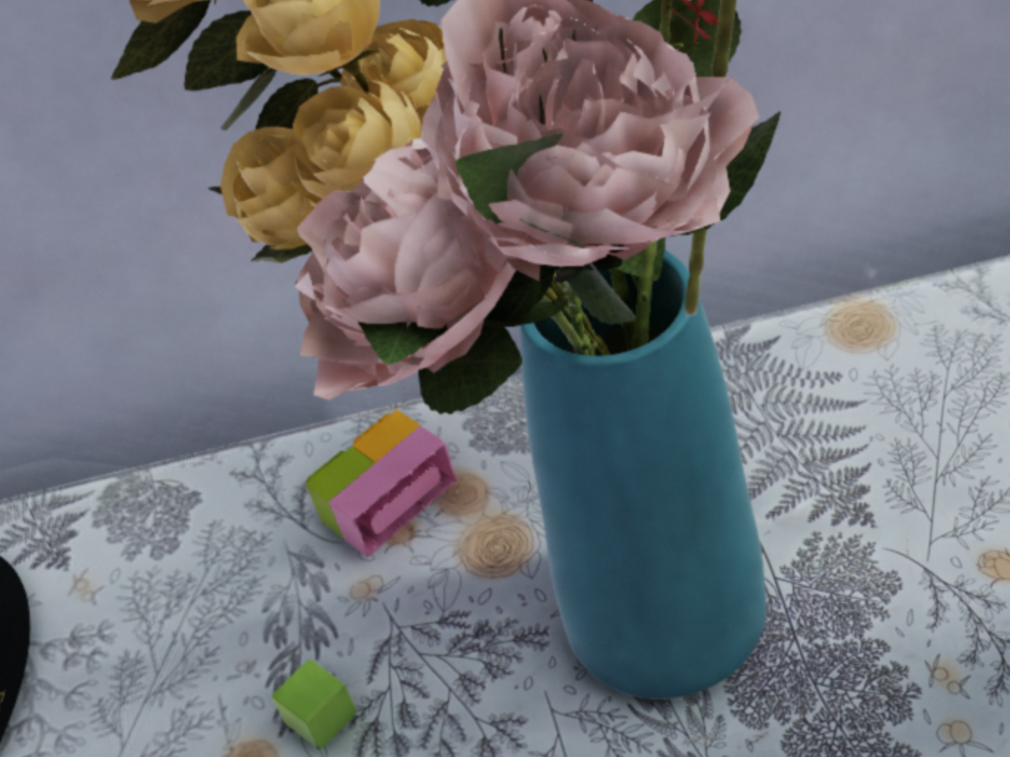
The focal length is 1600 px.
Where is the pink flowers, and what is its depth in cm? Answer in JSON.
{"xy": [519, 179], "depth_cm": 40.3}
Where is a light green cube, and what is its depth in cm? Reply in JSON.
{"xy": [321, 701], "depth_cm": 73.2}
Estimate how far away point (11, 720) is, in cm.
77.9
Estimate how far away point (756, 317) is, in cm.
90.4
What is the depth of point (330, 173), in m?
0.497
